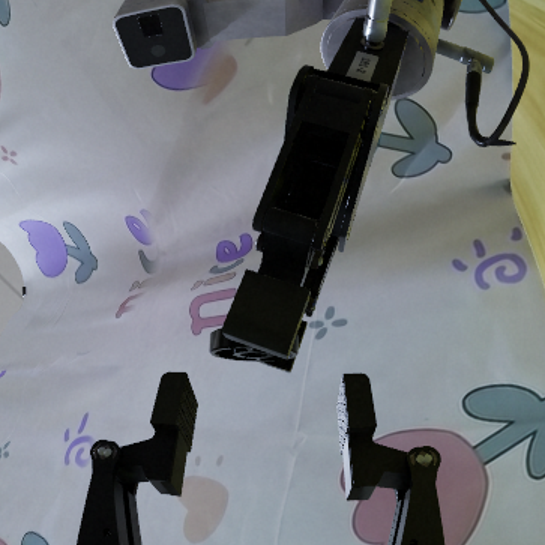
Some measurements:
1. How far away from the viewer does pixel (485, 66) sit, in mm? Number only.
162
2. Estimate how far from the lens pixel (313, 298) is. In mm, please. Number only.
138
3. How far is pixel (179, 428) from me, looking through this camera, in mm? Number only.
95
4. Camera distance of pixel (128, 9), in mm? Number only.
163
